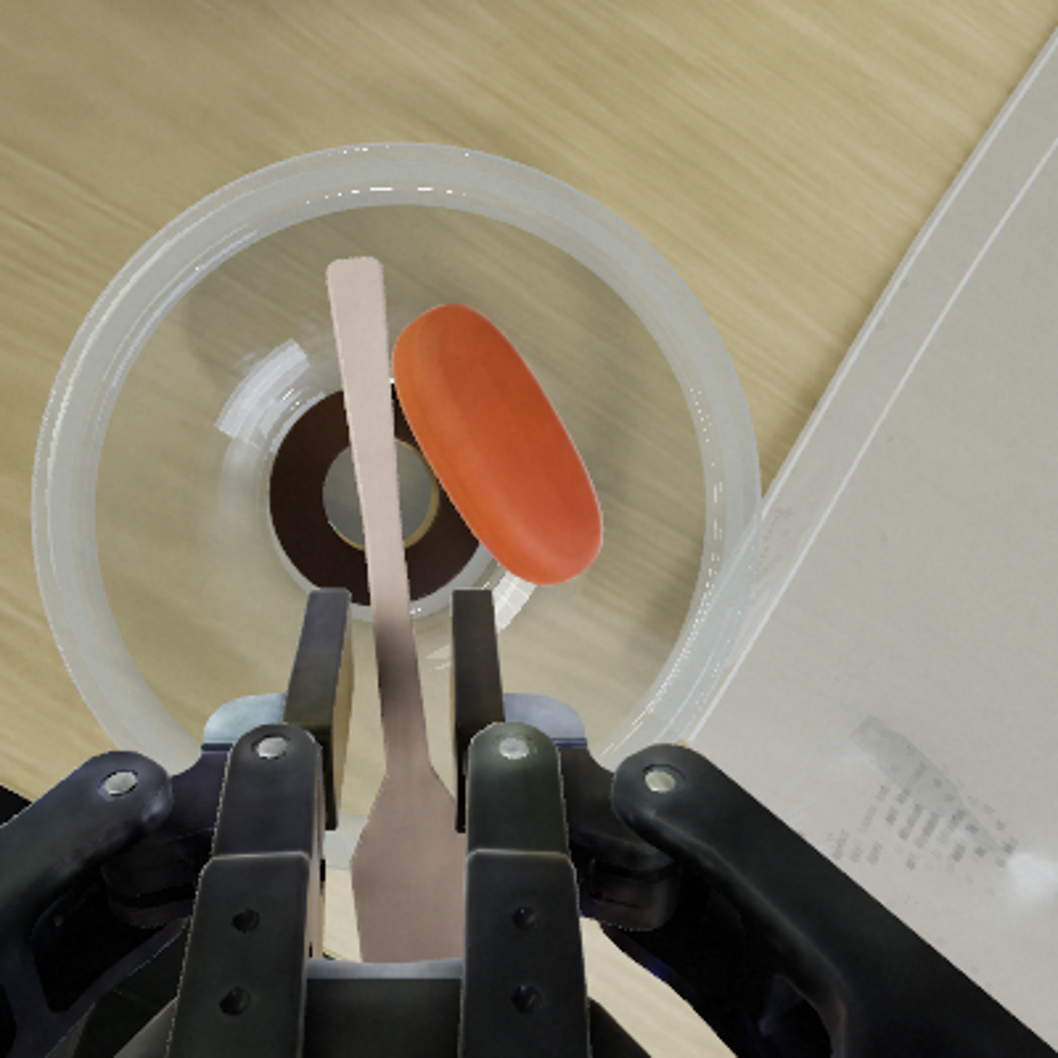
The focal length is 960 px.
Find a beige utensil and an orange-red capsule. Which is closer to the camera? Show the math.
Beige utensil: pixel (413, 845), depth ~ 16.5 cm
Orange-red capsule: pixel (509, 472), depth ~ 26.1 cm
Depths: 16.5 < 26.1
Closer to the camera: beige utensil
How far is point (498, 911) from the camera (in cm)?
9.9
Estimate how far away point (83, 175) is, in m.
0.288
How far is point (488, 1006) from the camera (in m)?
0.090
